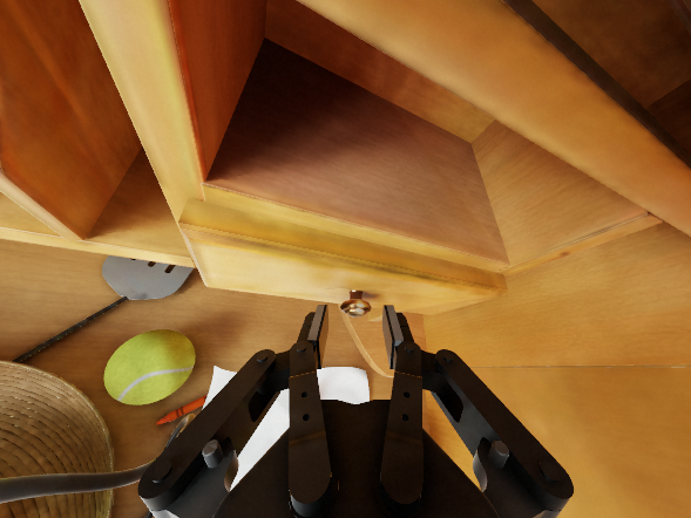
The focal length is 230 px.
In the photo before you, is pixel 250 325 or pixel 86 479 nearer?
pixel 86 479

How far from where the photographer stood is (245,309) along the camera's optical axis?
31.3 cm

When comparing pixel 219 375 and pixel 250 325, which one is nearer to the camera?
pixel 219 375

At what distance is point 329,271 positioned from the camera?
132mm

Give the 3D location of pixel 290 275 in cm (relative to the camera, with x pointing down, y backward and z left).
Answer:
(1.0, -14.0, 3.3)

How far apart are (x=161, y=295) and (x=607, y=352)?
44.8 cm

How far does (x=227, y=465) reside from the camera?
82 millimetres

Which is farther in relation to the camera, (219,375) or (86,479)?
(219,375)

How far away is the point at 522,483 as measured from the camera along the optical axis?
0.237 ft

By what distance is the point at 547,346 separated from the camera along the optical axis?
21.9 cm

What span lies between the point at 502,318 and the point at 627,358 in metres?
0.101

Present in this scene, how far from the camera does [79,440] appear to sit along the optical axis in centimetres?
19.8

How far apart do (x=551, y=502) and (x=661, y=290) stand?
205mm

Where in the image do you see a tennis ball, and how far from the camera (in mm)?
[147, 373], 204 mm

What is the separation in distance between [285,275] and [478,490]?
122 millimetres

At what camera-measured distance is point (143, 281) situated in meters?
0.278

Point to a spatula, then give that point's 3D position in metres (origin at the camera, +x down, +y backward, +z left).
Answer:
[135, 274], at (0.018, -0.277, 0.244)

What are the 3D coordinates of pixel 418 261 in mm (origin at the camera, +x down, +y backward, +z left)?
(2, -144, -48)

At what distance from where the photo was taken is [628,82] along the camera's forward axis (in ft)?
0.544
